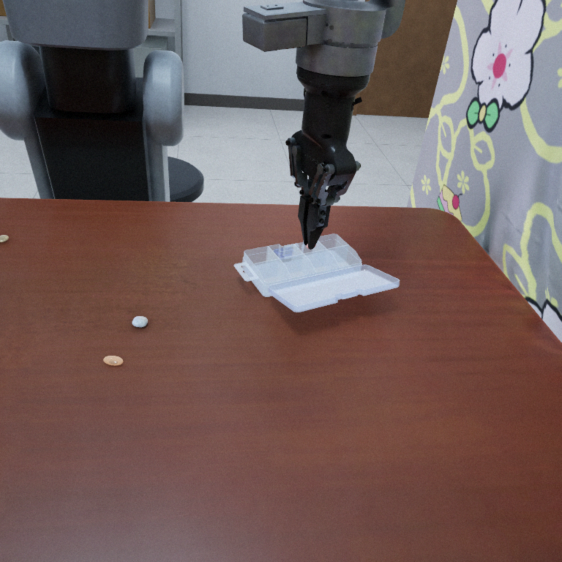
Which is farther out, the surface at (326, 407) or the clear plastic compartment box near (268, 271)?
A) the surface at (326, 407)
B) the clear plastic compartment box near (268, 271)
B)

Work out how far the surface at (465, 557) is from the camera's viewpoint.
A) 23.5 cm
B) 37.3 cm
C) 14.9 cm
D) 59.1 cm
B)

How far is the surface at (128, 386) from me, looking through this camera?
A) 47.6 cm
B) 85.1 cm
A)

